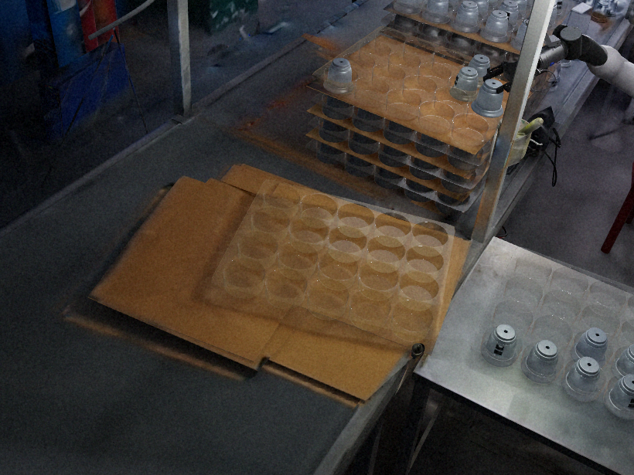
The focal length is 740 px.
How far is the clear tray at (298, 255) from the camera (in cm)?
190.1
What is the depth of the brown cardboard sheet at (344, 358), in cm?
175.8
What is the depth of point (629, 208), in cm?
328.1
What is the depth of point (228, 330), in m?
1.737
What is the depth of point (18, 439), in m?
1.484
